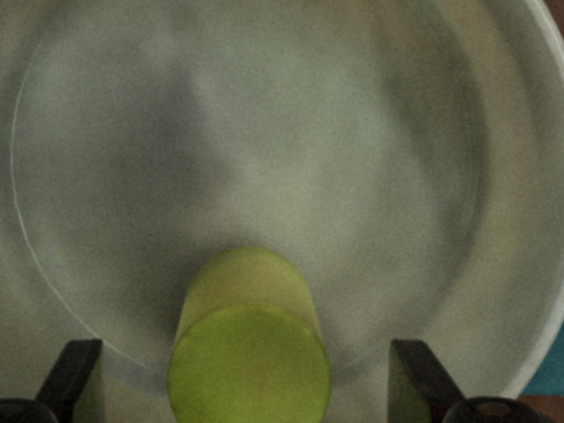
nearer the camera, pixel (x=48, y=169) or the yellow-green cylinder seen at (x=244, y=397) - The yellow-green cylinder seen at (x=244, y=397).
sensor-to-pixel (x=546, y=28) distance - 17.9 centimeters.
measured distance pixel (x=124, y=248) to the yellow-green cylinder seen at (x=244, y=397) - 6.7 centimeters.
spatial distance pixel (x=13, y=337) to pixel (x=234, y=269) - 4.8 centimeters.
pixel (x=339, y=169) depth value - 23.9 centimeters.
